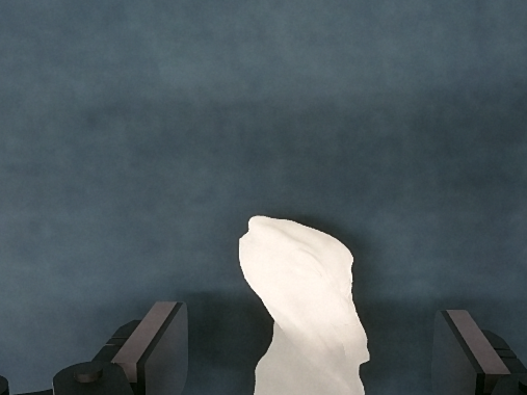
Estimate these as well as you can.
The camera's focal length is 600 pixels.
The sideways correction needed to align the end effector with the point at (111,285) is 2in to the left.
In gripper coordinates, the offset from the fingertips to the point at (411,301) is 1in to the right, 0in up and 0in forward.
The gap between the jaw tips and the point at (242,367) is about 1in.
The point at (111,285) sits 6in from the camera.
